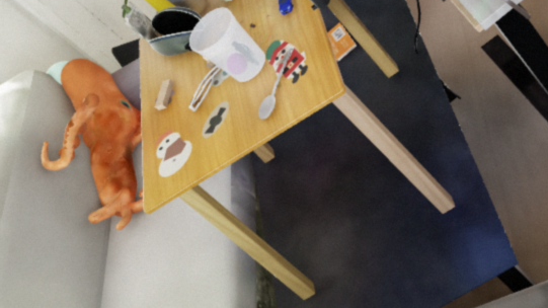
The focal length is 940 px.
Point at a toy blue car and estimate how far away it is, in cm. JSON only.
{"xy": [285, 8], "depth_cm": 210.5}
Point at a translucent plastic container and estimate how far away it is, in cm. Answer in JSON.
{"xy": [222, 30], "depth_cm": 206.1}
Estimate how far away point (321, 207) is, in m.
2.475
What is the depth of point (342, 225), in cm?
239.1
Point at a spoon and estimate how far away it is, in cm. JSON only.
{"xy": [262, 112], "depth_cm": 194.7}
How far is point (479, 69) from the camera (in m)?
3.075
